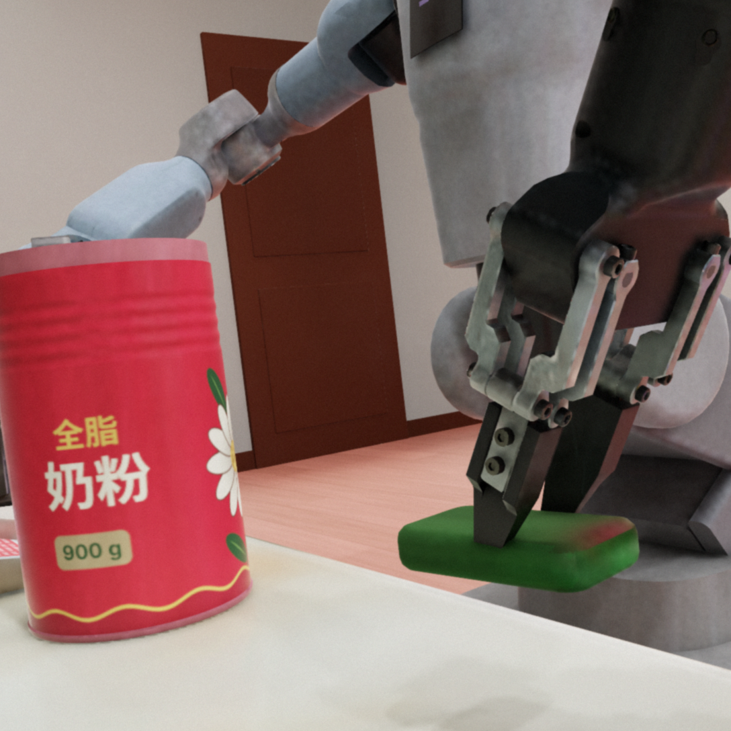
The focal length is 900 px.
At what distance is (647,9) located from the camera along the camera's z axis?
0.746 ft

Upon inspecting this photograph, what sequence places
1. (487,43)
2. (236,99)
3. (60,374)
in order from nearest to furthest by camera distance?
(60,374) < (487,43) < (236,99)

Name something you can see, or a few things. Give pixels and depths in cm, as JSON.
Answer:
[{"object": "red milk tin", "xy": [143, 470], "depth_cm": 47.8}, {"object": "green rounded block", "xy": [578, 549], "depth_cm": 26.9}]

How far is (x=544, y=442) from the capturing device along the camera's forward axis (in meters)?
0.263

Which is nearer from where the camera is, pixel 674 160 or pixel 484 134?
pixel 674 160

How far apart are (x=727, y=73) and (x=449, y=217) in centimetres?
59.5

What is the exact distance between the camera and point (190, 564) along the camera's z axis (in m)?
0.490

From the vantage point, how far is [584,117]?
248 millimetres

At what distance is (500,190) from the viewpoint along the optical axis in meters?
0.751

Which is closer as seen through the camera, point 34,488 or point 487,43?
point 34,488

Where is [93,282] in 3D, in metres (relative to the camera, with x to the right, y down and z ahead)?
(-0.141, -0.043, 0.471)

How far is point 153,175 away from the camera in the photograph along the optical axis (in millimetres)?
1142

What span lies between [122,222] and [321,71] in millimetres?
293

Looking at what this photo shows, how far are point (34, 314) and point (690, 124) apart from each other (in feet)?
1.167

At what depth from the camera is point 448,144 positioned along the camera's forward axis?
0.796m

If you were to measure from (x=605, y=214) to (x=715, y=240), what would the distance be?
73mm

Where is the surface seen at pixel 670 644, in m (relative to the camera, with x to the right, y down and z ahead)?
(0.262, 0.240, 0.759)

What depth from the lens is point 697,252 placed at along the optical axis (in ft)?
0.896
